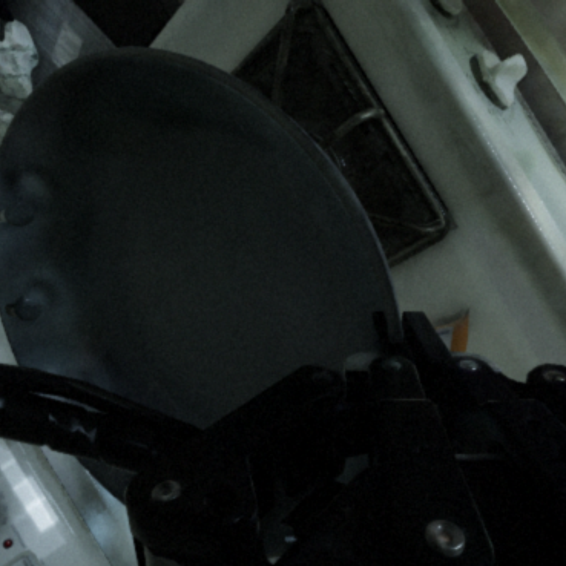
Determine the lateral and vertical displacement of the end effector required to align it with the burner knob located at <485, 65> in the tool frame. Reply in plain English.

Shift 109mm to the right and 112mm up.

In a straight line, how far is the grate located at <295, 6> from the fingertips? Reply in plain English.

That's about 297mm.

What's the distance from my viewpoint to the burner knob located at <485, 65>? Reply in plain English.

Close to 369mm.

